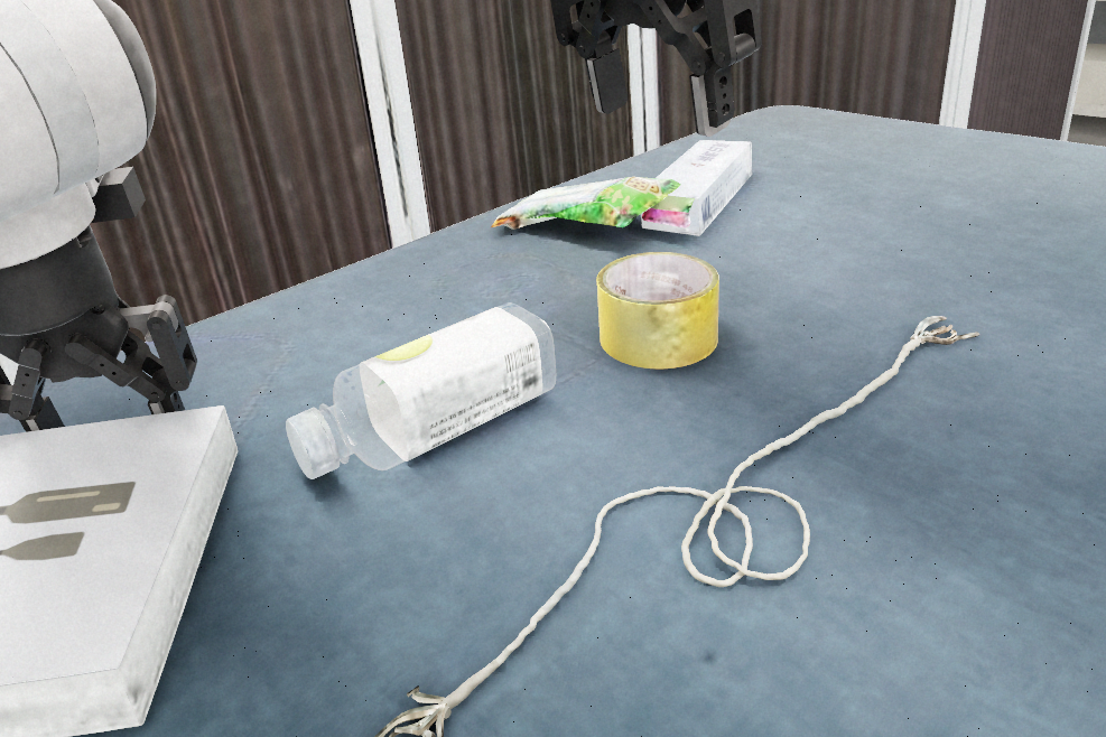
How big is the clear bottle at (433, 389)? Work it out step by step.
True span ≈ 15.9 cm
Edges: (332, 434), (552, 337)
Span in pixels = √((552 - 332)² + (434 - 337)²) = 240 px
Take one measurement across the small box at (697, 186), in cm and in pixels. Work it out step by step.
True span ≈ 7.4 cm
Edges: (672, 164), (723, 208)
Span in pixels = √((723 - 672)² + (208 - 164)²) = 67 px
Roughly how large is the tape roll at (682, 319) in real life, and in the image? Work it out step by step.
True span ≈ 8.7 cm
Edges: (598, 310), (718, 310)
Span in pixels = 718 - 598 = 120 px
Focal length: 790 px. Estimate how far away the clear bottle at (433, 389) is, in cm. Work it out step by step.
Depth = focal length × true span / span in pixels = 790 × 15.9 / 240 = 52.3 cm
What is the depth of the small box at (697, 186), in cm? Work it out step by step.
Depth = focal length × true span / span in pixels = 790 × 7.4 / 67 = 87.3 cm
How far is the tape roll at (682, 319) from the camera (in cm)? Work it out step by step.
Depth = focal length × true span / span in pixels = 790 × 8.7 / 120 = 57.3 cm
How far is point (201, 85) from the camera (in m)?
1.051
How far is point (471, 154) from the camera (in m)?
1.332
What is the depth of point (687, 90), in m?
1.579
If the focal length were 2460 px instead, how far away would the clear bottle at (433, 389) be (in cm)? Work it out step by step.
Depth = focal length × true span / span in pixels = 2460 × 15.9 / 240 = 163.0 cm
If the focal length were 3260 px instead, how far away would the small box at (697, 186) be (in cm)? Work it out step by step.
Depth = focal length × true span / span in pixels = 3260 × 7.4 / 67 = 360.1 cm
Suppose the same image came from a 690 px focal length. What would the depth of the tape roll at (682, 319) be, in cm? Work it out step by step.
Depth = focal length × true span / span in pixels = 690 × 8.7 / 120 = 50.0 cm
